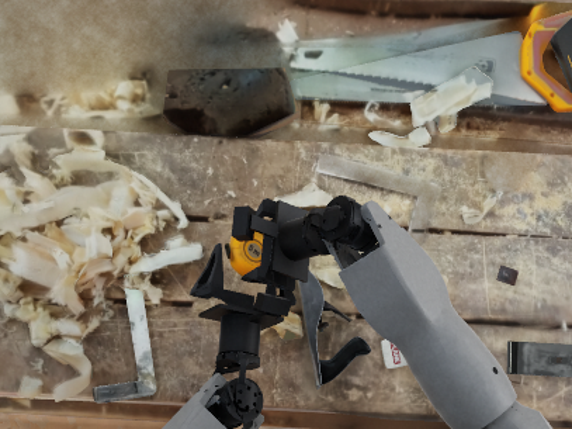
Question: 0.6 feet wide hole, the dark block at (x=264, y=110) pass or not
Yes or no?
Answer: yes

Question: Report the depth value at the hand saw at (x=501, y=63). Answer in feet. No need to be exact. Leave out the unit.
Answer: 9

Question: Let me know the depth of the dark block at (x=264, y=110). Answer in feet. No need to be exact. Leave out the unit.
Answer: 9

